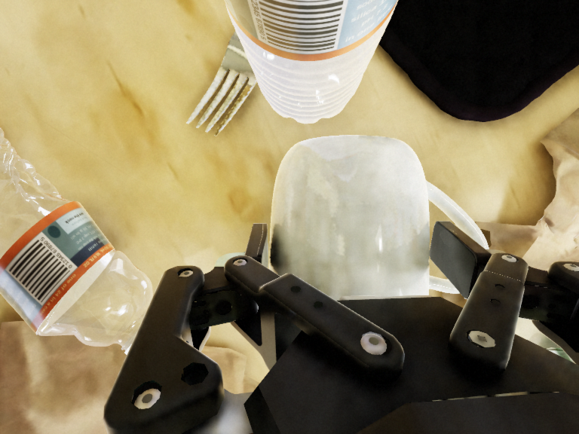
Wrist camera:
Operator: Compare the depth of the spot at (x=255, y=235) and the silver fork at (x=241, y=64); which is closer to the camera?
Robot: spot at (x=255, y=235)
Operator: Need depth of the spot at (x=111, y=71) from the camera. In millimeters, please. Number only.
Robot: 205
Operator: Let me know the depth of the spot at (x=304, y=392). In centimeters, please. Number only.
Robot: 6.7
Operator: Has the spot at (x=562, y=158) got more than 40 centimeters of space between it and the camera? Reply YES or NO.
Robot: NO.
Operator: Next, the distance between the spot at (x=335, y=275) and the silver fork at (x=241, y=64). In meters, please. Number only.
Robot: 0.150
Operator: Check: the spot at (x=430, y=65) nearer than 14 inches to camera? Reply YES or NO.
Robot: YES.
